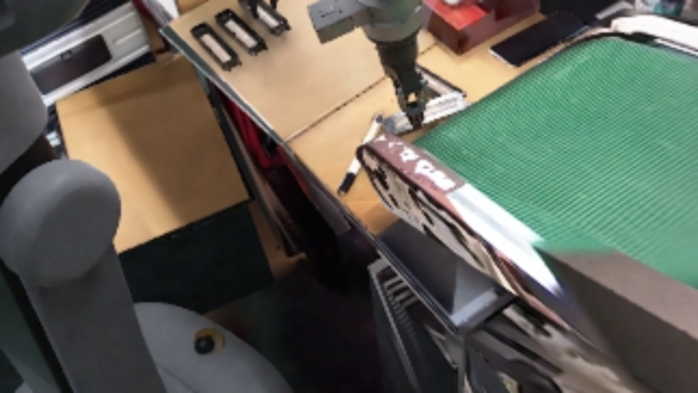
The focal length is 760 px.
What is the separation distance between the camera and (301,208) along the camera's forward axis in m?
1.720

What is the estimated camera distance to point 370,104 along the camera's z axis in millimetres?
1093

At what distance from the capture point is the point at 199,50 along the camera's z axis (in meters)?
1.198

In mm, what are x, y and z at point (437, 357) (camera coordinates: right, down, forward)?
(127, 233, 1109)

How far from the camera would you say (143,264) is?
1.551 m

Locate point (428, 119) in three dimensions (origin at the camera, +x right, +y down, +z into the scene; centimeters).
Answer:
(10.7, -10.4, 103.9)

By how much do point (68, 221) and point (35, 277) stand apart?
6.9 centimetres

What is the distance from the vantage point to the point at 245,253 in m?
1.665

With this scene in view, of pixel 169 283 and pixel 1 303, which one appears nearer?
pixel 1 303

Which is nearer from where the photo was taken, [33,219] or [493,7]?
[33,219]

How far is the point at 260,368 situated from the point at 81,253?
2.078 feet

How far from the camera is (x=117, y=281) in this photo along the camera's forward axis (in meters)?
0.959

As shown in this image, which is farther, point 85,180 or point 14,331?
point 14,331

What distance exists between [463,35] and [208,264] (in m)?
0.807

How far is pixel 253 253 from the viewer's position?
1.678 meters

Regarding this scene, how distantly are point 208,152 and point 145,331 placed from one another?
15.64 inches

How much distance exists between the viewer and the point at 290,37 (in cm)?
119.2

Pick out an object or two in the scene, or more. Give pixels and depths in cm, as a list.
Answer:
- tan rectangular panel (294, 91): 111.8 cm
